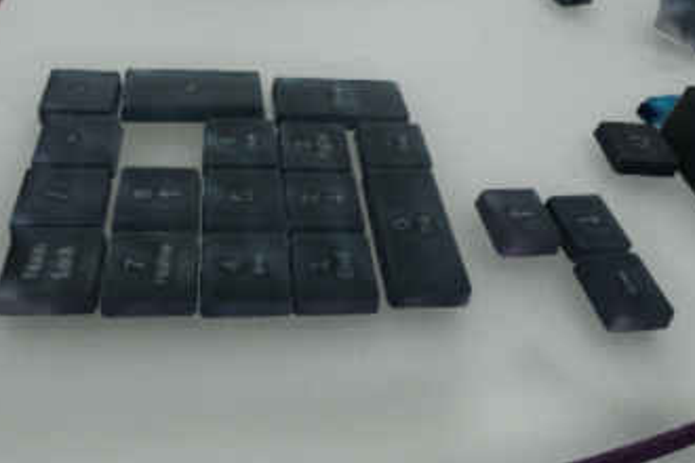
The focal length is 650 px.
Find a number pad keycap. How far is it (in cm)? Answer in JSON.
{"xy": [260, 264], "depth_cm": 11.9}
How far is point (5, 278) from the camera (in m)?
0.11
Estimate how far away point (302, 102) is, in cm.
15.6
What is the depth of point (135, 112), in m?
0.15
